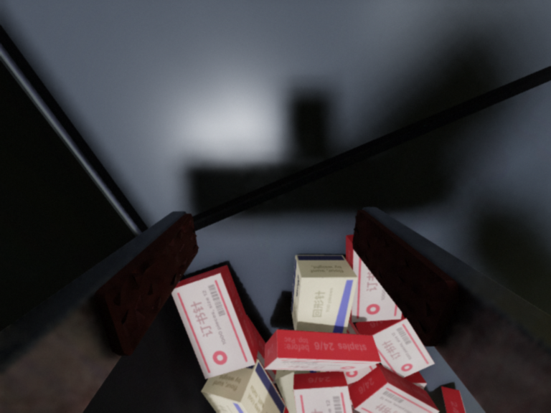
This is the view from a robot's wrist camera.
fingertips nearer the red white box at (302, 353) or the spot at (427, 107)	red white box at (302, 353)
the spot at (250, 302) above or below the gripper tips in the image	below
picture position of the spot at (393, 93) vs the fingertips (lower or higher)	higher
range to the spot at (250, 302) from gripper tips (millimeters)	110
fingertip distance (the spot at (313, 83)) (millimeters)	88
